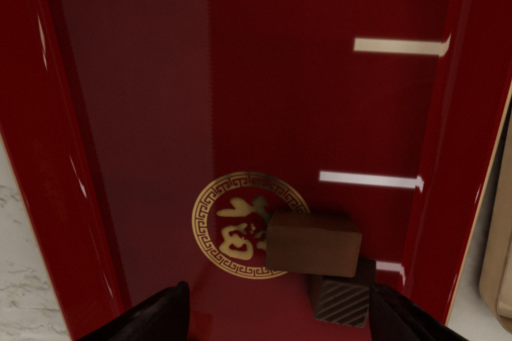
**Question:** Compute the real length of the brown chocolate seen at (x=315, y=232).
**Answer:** About 4 cm

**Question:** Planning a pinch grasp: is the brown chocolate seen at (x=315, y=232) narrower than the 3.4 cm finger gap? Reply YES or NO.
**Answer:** YES

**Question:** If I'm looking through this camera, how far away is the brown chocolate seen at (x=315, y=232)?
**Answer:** About 10 cm

